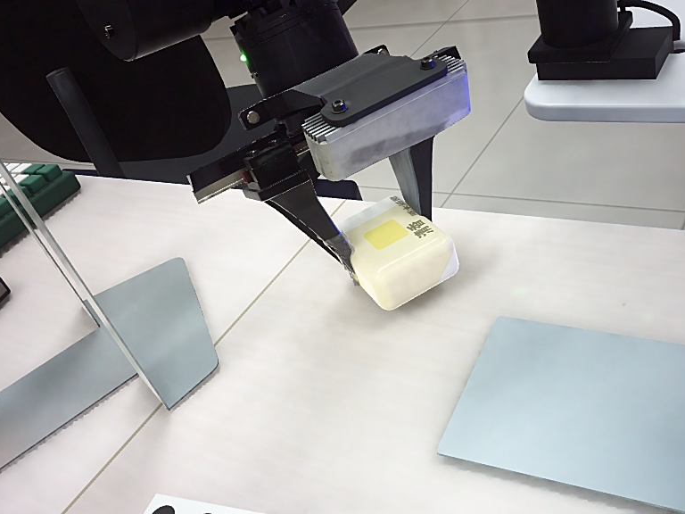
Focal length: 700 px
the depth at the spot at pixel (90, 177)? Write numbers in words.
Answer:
six hundred ninety-six millimetres
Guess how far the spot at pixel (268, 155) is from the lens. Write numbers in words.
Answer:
three hundred fifty-seven millimetres
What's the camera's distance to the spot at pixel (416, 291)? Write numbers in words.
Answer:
three hundred eighty-one millimetres
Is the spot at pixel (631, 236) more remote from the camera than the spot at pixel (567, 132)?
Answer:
no
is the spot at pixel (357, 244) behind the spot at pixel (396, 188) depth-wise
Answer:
no
